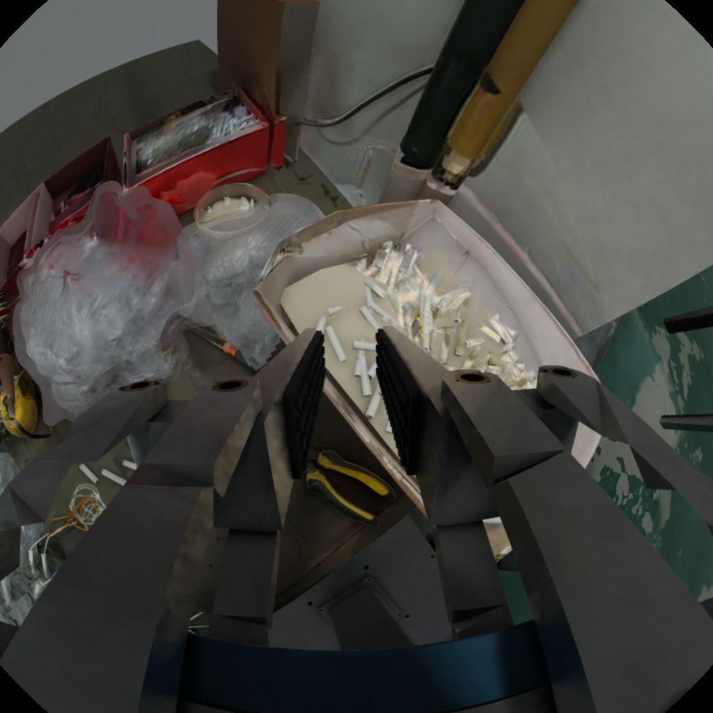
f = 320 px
Which has the larger distance to the camera, pixel 513,407 or the yellow black pliers at 328,457? Reply in plain English. The yellow black pliers at 328,457 is further away.
Which sits closer to the camera, pixel 377,613 or pixel 306,282, in this frame? Reply in plain English. Should be pixel 306,282.
Does pixel 85,175 lie farther from the camera than pixel 177,475? (yes/no) yes
How far away does pixel 5,382 sit from the point where this was shot? Reply in plain English. It's 19.1 cm away.
the depth at pixel 356,262? Reply in plain English. I'd say 28.6 cm.
